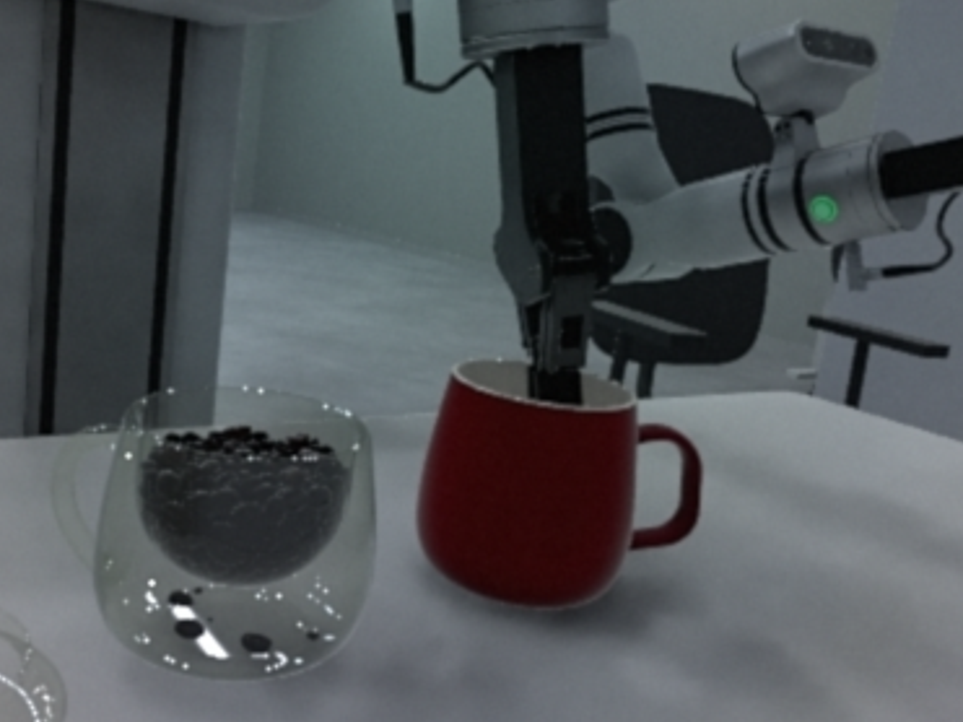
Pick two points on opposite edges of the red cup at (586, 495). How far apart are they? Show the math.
Physical size: about 12.7 cm
Edges: (423, 465), (698, 517)
Size in the image = sqrt((698 - 423)^2 + (517 - 465)^2) = 280 px
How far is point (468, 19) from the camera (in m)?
0.343
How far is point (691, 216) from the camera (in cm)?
59.0
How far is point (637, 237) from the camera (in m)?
0.622
